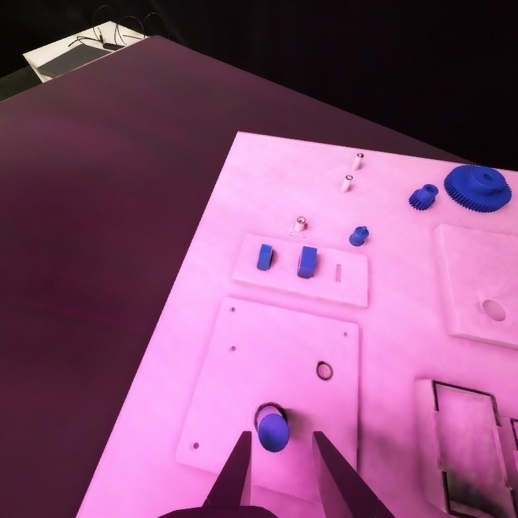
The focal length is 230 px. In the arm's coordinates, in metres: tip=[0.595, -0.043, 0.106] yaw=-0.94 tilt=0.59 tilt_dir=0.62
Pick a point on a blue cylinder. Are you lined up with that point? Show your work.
Blue cylinder: pixel (274, 440)
Going straight down, the gripper lands at: (279, 436)
Error right in the image ~ -0.003 m
Error up in the image ~ -0.002 m
Image right, in the arm's axes = (cos(yaw), sin(yaw)) = (cos(-0.94), sin(-0.94)) = (0.590, -0.808)
Image up, in the arm's axes = (-sin(yaw), cos(yaw)) = (0.808, 0.590)
Move = error right * image right + error up * image up = -0.003 * (0.590, -0.808) + (-0.002) * (0.808, 0.590) = (-0.003, 0.001) m
Target = tip + move = (0.595, -0.043) + (-0.003, 0.001) = (0.592, -0.042) m
Length of the move = sqrt((-0.003)**2 + 0.001**2) = 0.003 m
Lined up (within 0.02 m)? 0.003 < 0.02, so yes
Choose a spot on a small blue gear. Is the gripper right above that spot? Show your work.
Small blue gear: pixel (420, 203)
Going straight down, the gripper lands at: (279, 436)
Error right in the image ~ 0.158 m
Error up in the image ~ 0.189 m
Image right, in the arm's axes = (cos(yaw), sin(yaw)) = (cos(-0.94), sin(-0.94)) = (0.590, -0.808)
Image up, in the arm's axes = (-sin(yaw), cos(yaw)) = (0.808, 0.590)
Move = error right * image right + error up * image up = 0.158 * (0.590, -0.808) + 0.189 * (0.808, 0.590) = (0.246, -0.016) m
Target = tip + move = (0.595, -0.043) + (0.246, -0.016) = (0.841, -0.059) m
Length of the move = sqrt(0.246**2 + (-0.016)**2) = 0.247 m
Lined up (within 0.02 m)? 0.247 >= 0.02, so no
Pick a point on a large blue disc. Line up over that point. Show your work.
Large blue disc: pixel (485, 195)
Going straight down, the gripper lands at: (279, 436)
Error right in the image ~ 0.228 m
Error up in the image ~ 0.198 m
Image right, in the arm's axes = (cos(yaw), sin(yaw)) = (cos(-0.94), sin(-0.94)) = (0.590, -0.808)
Image up, in the arm's axes = (-sin(yaw), cos(yaw)) = (0.808, 0.590)
Move = error right * image right + error up * image up = 0.228 * (0.590, -0.808) + 0.198 * (0.808, 0.590) = (0.295, -0.067) m
Target = tip + move = (0.595, -0.043) + (0.295, -0.067) = (0.890, -0.110) m
Length of the move = sqrt(0.295**2 + (-0.067)**2) = 0.303 m
Lined up to begin with (within 0.02 m)? 0.303 >= 0.02, so no
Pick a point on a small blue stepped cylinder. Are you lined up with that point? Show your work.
Small blue stepped cylinder: pixel (355, 241)
Going straight down, the gripper lands at: (279, 436)
Error right in the image ~ 0.082 m
Error up in the image ~ 0.143 m
Image right, in the arm's axes = (cos(yaw), sin(yaw)) = (cos(-0.94), sin(-0.94)) = (0.590, -0.808)
Image up, in the arm's axes = (-sin(yaw), cos(yaw)) = (0.808, 0.590)
Move = error right * image right + error up * image up = 0.082 * (0.590, -0.808) + 0.143 * (0.808, 0.590) = (0.164, 0.018) m
Target = tip + move = (0.595, -0.043) + (0.164, 0.018) = (0.759, -0.025) m
Length of the move = sqrt(0.164**2 + 0.018**2) = 0.165 m
Lined up (within 0.02 m)? 0.165 >= 0.02, so no
